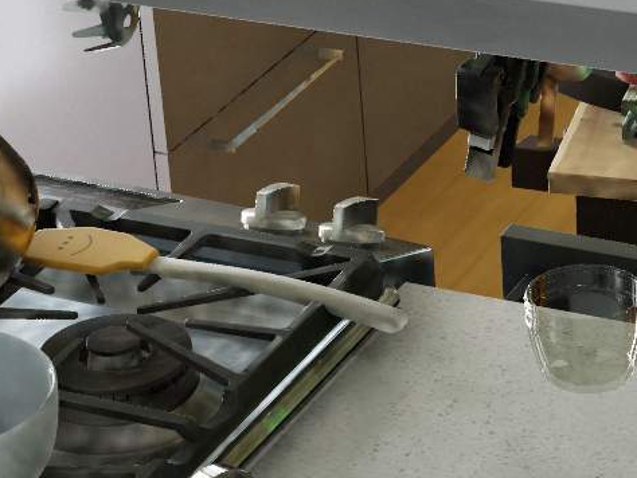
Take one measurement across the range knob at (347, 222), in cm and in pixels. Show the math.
True span ≈ 4.3 cm
Edges: (322, 222), (375, 222)
Span in the image = 375 - 322 = 53 px
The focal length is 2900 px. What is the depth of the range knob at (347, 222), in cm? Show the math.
Depth = focal length · true span / span in the image = 2900 · 4.3 / 53 = 235.3 cm
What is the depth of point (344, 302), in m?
2.087
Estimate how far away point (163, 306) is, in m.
2.109
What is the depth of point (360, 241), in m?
2.210
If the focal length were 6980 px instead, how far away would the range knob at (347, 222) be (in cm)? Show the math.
Depth = focal length · true span / span in the image = 6980 · 4.3 / 53 = 566.3 cm
